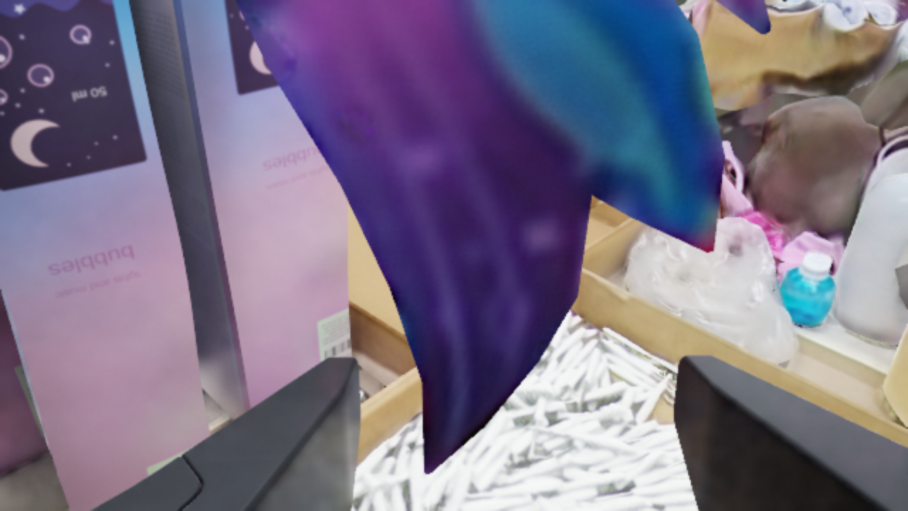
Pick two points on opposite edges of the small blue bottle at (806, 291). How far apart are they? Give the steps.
True size ≈ 5.1 cm
Endpoints: (797, 323), (812, 274)
Size in the image = √((812 - 797)² + (323 - 274)²) = 51 px
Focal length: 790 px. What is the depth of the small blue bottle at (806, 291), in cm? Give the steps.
Distance from the camera = focal length × true size / size in the image = 790 × 5.1 / 51 = 79.0 cm
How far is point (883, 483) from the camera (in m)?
0.068
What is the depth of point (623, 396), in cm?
64.7
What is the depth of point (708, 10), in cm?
82.1
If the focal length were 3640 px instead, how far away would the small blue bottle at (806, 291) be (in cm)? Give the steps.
Distance from the camera = focal length × true size / size in the image = 3640 × 5.1 / 51 = 364.0 cm
